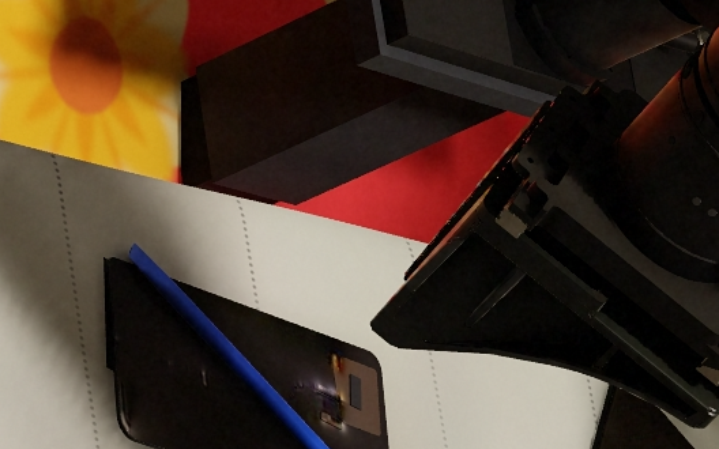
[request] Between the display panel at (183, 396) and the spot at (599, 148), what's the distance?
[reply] 0.23m
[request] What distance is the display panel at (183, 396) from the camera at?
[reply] 1.71m
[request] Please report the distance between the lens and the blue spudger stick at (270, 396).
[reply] 1.74m
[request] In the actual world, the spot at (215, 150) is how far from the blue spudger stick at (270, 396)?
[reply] 0.29m
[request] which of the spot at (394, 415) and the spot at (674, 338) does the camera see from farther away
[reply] The spot at (394, 415)
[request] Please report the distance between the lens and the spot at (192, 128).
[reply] 2.03m
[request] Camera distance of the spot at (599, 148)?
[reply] 1.55m
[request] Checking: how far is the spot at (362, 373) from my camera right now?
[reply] 1.79m
